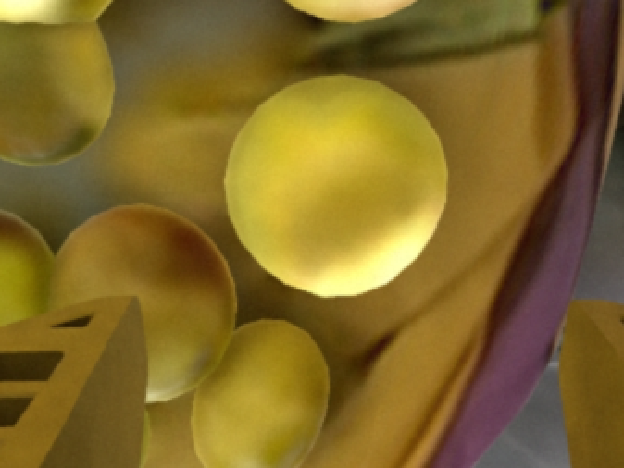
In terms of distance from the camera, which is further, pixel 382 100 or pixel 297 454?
pixel 297 454

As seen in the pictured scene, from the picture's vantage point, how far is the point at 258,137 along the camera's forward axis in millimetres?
163

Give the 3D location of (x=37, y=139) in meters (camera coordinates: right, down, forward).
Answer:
(-0.040, -0.014, 0.138)

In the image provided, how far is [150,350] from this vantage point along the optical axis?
0.602 ft

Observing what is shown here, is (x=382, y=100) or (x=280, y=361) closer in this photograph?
(x=382, y=100)

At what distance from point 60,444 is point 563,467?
561 mm

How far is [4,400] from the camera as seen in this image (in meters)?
0.098

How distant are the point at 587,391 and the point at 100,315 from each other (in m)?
0.062

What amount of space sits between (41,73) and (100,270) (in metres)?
0.059

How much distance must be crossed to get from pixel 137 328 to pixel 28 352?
0.022 metres

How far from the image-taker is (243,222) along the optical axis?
165mm

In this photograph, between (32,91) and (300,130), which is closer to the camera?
(32,91)

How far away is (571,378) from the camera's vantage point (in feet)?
0.425

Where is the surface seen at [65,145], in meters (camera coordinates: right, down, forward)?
(-0.037, -0.013, 0.142)

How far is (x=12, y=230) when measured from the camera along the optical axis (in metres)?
0.192

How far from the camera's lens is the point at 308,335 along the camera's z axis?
212 millimetres

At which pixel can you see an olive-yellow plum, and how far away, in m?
[26, 87], 0.133 m

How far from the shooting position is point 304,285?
0.167 m

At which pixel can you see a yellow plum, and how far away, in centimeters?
(350, 189), 15.5 centimeters
